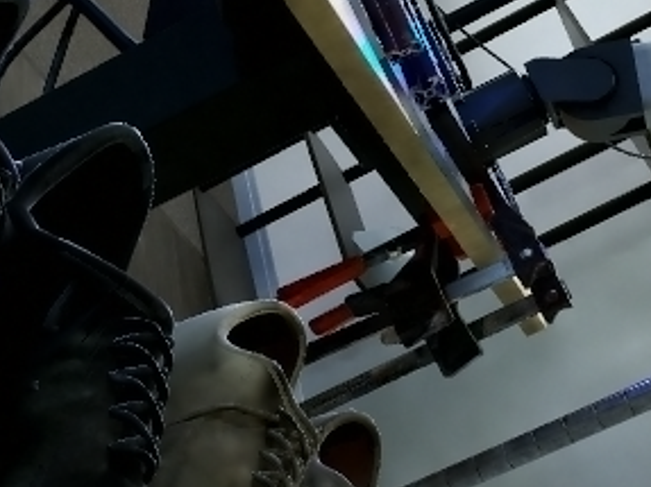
In camera coordinates, the spot at column 3, row 46 has a depth of 486 millimetres.
The camera is separated from the spot at column 28, row 436 by 417 millimetres.
In the depth comparison of the spot at column 357, row 21 and the clamp near column 454, row 356, the closer one is the spot at column 357, row 21.
The actual distance between the spot at column 200, row 116 and the clamp near column 454, row 356 is close to 324 millimetres.
Seen from the camera, the spot at column 200, row 116 lies at a depth of 849 millimetres.
From the viewpoint of this photo, the spot at column 375, row 3 is 804 millimetres away.
